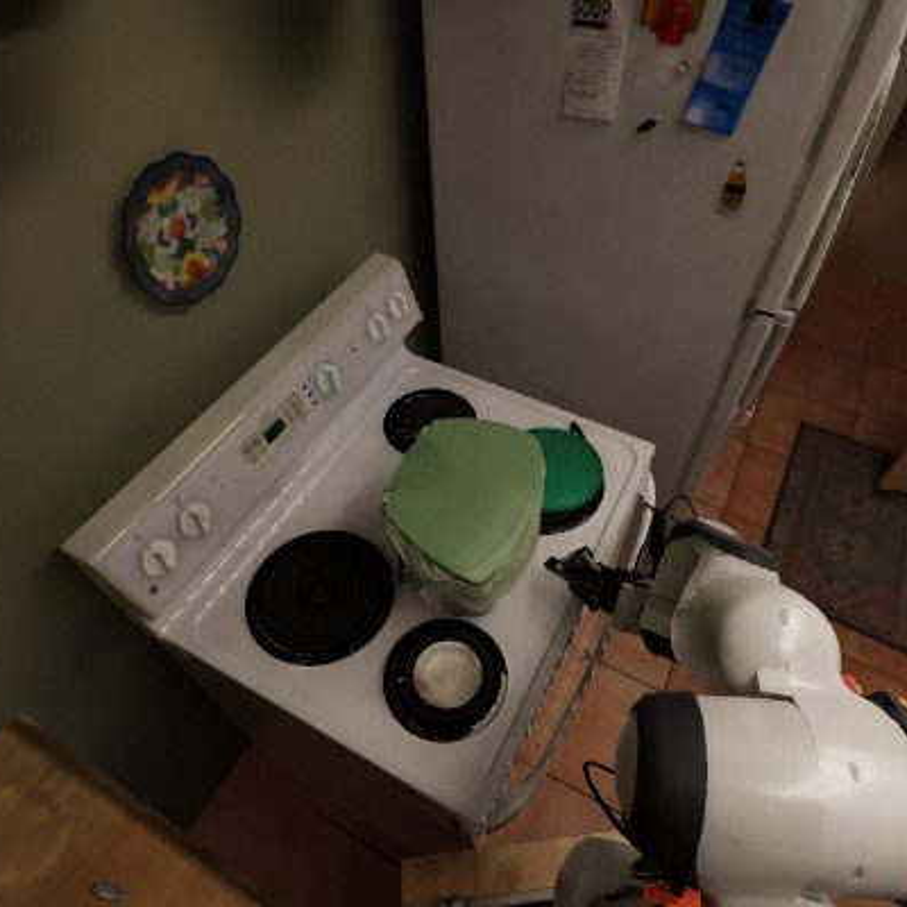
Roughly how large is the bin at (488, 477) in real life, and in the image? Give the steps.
Actual size ≈ 21.8 cm
Endpoints: (401, 460), (530, 524)
Apparent size = √((530 − 401)² + (524 − 460)²) = 144 px
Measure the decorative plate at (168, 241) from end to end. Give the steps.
Actual size ≈ 20.7 cm
Endpoints: (182, 152), (182, 303)
Apparent size = 303 − 152 = 151 px
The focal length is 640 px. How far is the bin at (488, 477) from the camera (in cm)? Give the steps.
Depth = focal length × actual size / apparent size = 640 × 21.8 / 144 = 96.9 cm
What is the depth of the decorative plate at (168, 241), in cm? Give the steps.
Depth = focal length × actual size / apparent size = 640 × 20.7 / 151 = 87.7 cm
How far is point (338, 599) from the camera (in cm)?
106.4
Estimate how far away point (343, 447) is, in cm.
128.1
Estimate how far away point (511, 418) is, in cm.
133.3
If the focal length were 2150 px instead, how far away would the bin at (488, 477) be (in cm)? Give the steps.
Depth = focal length × actual size / apparent size = 2150 × 21.8 / 144 = 325.5 cm
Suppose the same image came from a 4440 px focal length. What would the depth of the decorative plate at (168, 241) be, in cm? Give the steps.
Depth = focal length × actual size / apparent size = 4440 × 20.7 / 151 = 608.7 cm
